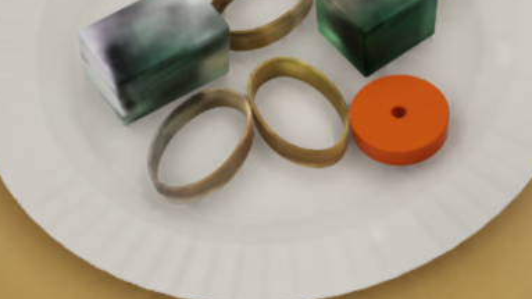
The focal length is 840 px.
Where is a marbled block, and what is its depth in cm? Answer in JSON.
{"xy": [146, 59], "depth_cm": 28.8}
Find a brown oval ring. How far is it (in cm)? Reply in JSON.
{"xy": [182, 110], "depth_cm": 30.0}
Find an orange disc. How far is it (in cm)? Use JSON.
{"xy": [402, 110], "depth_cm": 29.6}
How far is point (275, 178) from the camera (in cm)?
29.6
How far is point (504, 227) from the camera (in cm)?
28.4
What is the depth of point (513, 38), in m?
0.309
